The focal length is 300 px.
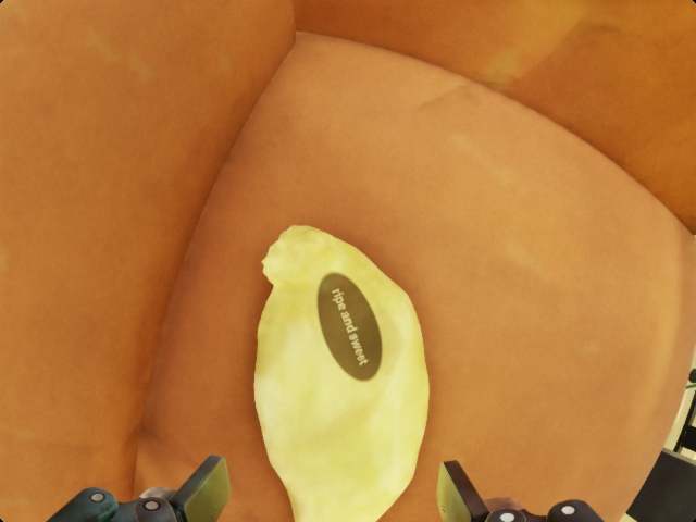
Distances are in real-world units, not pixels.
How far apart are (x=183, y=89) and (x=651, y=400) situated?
0.422 metres

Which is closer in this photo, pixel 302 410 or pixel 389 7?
pixel 302 410

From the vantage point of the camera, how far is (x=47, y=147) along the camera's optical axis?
0.061 m

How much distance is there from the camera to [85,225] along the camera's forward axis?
0.290ft

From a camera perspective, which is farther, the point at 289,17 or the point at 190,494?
the point at 289,17

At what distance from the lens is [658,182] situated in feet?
0.556

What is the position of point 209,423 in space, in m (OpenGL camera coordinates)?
(-0.090, -0.106, -0.160)

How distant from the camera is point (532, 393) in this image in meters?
0.156

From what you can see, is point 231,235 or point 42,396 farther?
point 231,235

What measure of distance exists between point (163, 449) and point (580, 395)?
30.6 cm

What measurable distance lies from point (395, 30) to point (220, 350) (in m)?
0.268

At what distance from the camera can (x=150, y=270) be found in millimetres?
140

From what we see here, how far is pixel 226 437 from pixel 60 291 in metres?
0.133

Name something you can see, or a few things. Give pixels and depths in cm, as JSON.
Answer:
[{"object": "yellow banana plush", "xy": [332, 438], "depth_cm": 12.0}]

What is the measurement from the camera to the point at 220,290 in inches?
6.73

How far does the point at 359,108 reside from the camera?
0.186 m

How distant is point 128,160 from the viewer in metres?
0.100

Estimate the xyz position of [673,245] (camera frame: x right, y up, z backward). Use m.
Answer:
(0.331, 0.016, -0.171)
